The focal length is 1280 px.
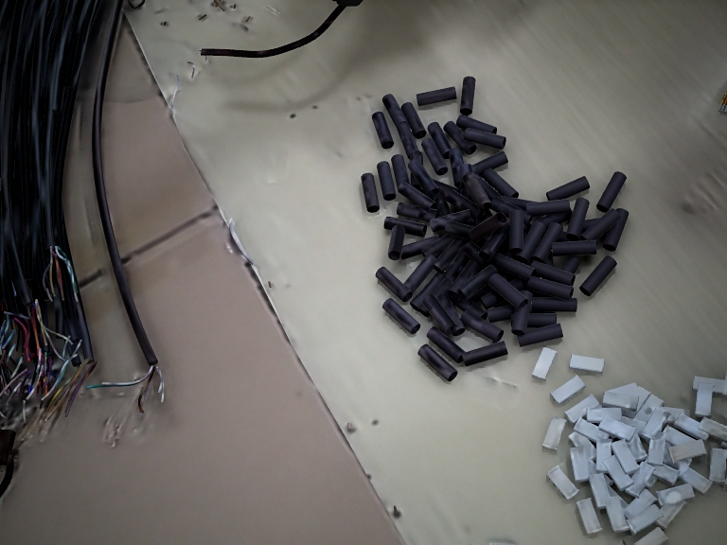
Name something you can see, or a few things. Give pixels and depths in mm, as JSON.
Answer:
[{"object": "black sleeve", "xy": [449, 373], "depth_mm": 581}, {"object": "light grey rectangular block", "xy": [684, 448], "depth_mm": 540}, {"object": "thin black cord", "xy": [243, 54], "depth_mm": 653}]

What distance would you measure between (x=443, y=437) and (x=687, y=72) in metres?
0.226

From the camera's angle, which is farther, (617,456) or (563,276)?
(563,276)

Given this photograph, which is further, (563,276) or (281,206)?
(281,206)

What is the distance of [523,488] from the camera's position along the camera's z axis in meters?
0.554

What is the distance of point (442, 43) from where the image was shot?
68.5cm

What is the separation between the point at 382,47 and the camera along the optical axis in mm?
692

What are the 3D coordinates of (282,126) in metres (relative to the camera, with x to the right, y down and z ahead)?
(-0.043, -0.078, 0.680)

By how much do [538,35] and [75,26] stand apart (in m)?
0.256

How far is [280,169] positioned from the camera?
0.666m

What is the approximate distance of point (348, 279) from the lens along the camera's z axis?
2.051 ft

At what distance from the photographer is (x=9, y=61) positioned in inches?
27.47

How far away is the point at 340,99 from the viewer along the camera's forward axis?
681mm

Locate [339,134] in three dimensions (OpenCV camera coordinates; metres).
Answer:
(-0.013, -0.072, 0.670)

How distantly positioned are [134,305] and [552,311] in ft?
0.668

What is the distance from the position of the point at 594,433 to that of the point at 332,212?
7.03 inches

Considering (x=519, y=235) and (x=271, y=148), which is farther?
(x=271, y=148)

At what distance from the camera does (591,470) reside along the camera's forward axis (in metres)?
0.548
